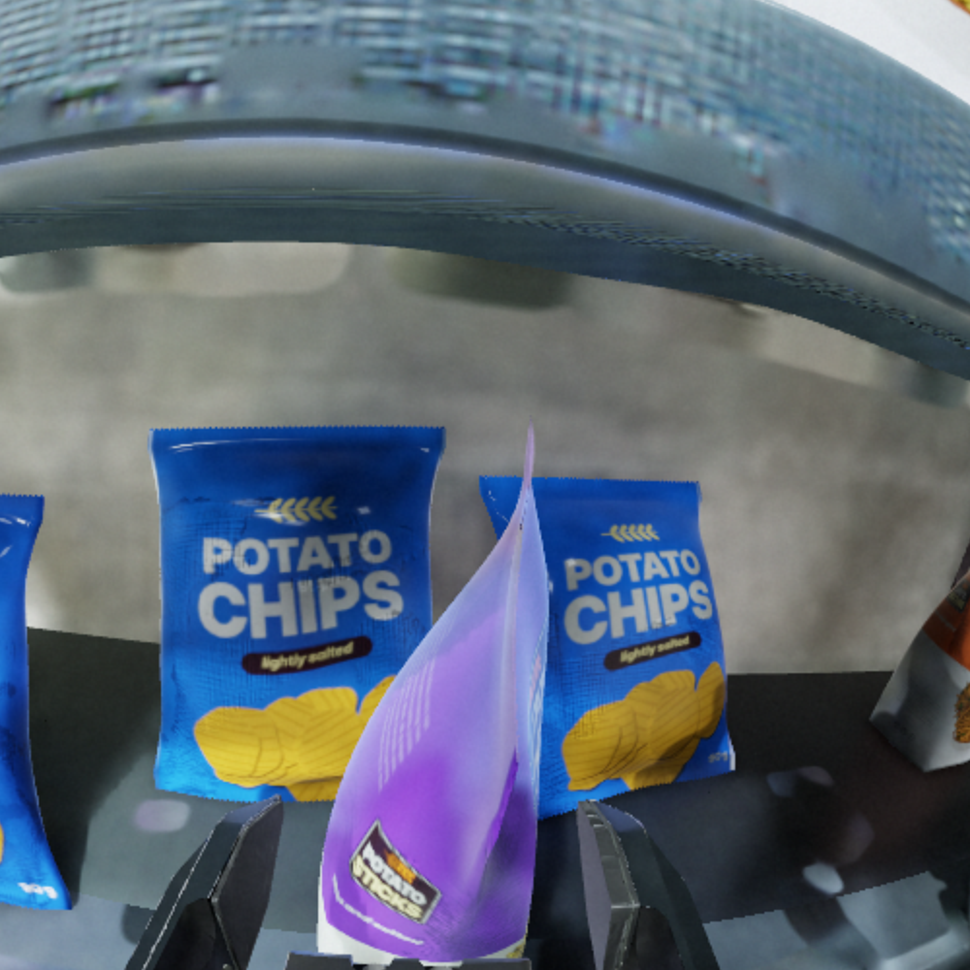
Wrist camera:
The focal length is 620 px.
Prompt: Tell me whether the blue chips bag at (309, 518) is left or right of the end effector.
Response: Going by the photo, left.

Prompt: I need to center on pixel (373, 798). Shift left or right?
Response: Left.

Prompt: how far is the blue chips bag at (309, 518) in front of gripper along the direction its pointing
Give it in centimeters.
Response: Close to 22.3 cm.

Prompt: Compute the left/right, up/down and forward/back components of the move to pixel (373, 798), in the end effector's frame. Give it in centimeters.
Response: The hand-frame displacement from the fingertips to pixel (373, 798) is 2.0 cm left, 1.8 cm down and 2.7 cm forward.

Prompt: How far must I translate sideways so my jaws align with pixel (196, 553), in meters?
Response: My estimate is 0.155 m left.

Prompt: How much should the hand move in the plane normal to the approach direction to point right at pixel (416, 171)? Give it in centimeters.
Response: Move the gripper 1.0 cm left and 20.0 cm up.

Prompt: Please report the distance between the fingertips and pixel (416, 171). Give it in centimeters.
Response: 22.8 cm from the fingertips.

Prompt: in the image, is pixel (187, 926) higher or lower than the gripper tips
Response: In the image, pixel (187, 926) appears lower than the gripper tips.

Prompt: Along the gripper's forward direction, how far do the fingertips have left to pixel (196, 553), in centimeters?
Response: 21.2 cm.

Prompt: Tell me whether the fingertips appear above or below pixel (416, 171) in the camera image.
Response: The fingertips appear below pixel (416, 171) in the camera image.

